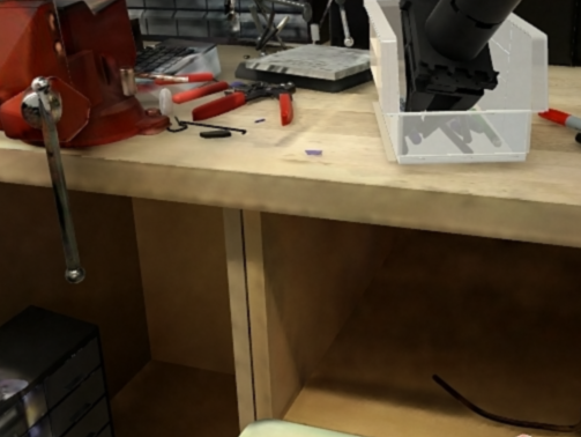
The grey slab at <323, 57> appears at a camera distance of 42.0 inches.
The red handled pliers at <285, 101> appears at a camera distance of 36.0 inches.
The spot at pixel <166, 67> appears at a camera distance of 39.8 inches.
